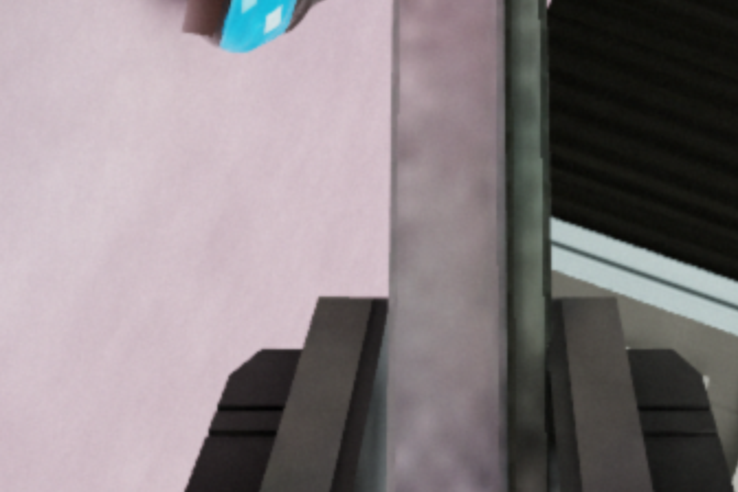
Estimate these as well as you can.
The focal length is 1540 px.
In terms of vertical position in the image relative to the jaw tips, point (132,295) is further up.
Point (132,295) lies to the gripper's left.
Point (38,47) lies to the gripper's left.
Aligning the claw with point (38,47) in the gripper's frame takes 13.0 cm left and 5.0 cm down.
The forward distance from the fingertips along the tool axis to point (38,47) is 29.9 cm.
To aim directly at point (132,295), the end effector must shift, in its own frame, down.
